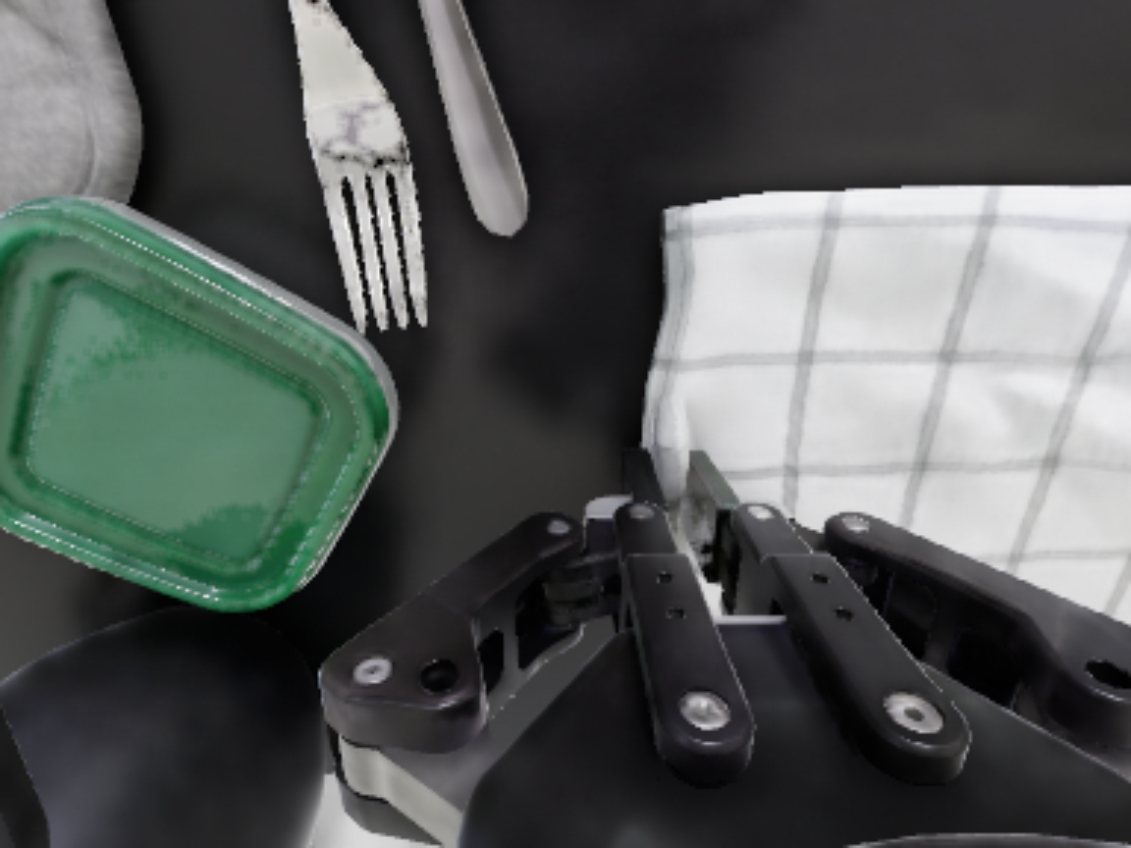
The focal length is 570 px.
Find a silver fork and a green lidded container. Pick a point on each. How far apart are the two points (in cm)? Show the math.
Silver fork: at (349, 131), depth ≈ 13.5 cm
Green lidded container: at (210, 254), depth ≈ 12.2 cm
Offset in the image plane ≈ 4.1 cm
Depth offset = 13.5 - 12.2 = 1.3 cm
Total distance = sqrt(offset in the image plane^2 + depth offset^2) = sqrt(4.1^2 + 1.3^2) = 4.3 cm
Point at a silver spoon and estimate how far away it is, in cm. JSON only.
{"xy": [487, 169], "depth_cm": 13.6}
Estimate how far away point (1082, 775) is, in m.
0.069
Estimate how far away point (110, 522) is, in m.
0.146
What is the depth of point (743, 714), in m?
0.069
